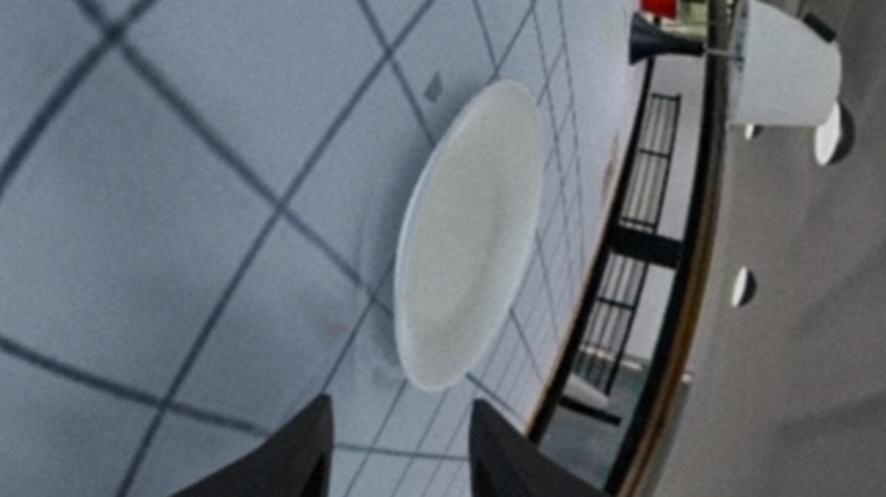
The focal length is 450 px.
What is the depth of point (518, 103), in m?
0.22
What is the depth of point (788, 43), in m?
0.47
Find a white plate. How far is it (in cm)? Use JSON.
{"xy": [451, 311], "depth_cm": 24.4}
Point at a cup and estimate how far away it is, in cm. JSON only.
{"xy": [655, 1], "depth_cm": 67.5}
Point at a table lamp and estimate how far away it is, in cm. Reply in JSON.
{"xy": [778, 78], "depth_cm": 49.4}
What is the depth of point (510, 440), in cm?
7.6
